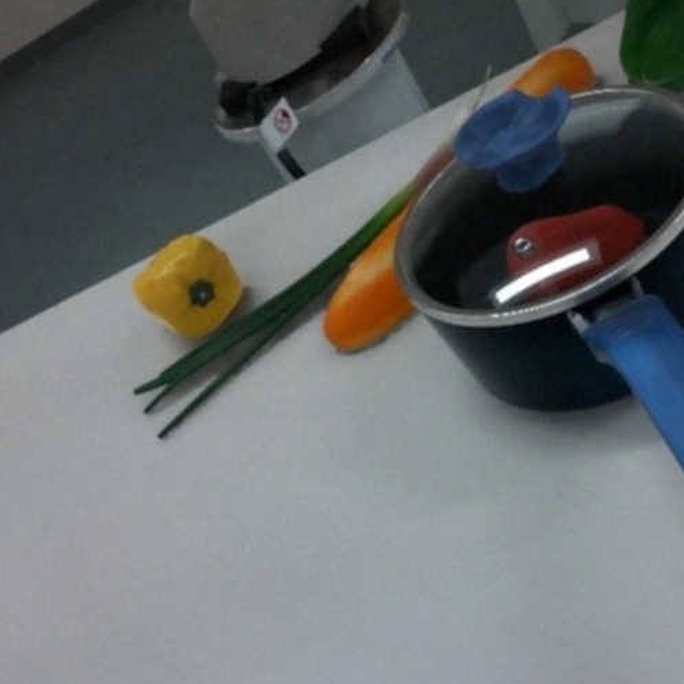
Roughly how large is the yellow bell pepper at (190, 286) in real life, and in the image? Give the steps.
Actual span: about 7.1 cm
Opposite edges: (160, 320), (223, 250)
Apparent span = sqrt((223 - 160)^2 + (320 - 250)^2) = 94 px
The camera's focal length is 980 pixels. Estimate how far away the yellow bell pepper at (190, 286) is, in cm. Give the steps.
Depth = focal length * actual span / apparent span = 980 * 7.1 / 94 = 74.0 cm
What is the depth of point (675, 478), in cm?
45.9
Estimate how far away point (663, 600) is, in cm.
42.2
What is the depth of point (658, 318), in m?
0.40
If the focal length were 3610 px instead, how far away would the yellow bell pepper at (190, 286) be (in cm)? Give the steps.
Depth = focal length * actual span / apparent span = 3610 * 7.1 / 94 = 272.7 cm
